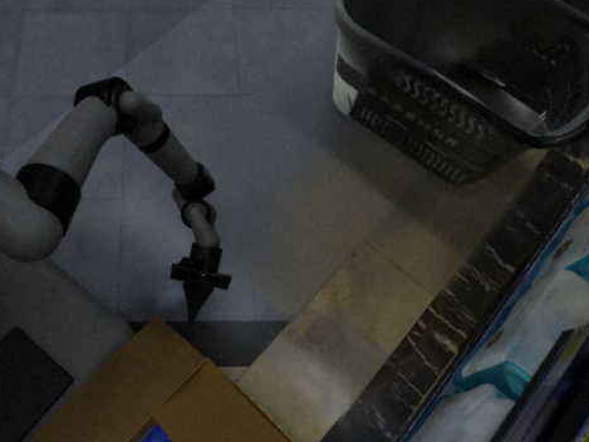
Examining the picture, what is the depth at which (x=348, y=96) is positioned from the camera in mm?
1524

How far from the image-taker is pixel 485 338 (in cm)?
129.1

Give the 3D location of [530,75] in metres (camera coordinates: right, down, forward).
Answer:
(0.533, -0.343, 1.531)

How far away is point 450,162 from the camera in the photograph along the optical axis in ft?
4.878

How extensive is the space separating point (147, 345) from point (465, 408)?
20.49 inches

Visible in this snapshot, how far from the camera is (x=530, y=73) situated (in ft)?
5.006

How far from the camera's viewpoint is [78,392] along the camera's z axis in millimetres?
1033

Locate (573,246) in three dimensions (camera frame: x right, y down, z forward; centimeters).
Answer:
(49.8, 4.1, 125.3)

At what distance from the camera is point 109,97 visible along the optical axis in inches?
34.21

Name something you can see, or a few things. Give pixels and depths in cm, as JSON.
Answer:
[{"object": "black shopping basket", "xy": [445, 13], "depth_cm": 154.1}]

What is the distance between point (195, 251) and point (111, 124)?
0.336 metres

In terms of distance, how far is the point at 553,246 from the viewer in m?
1.380

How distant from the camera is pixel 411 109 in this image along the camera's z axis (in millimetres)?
1410
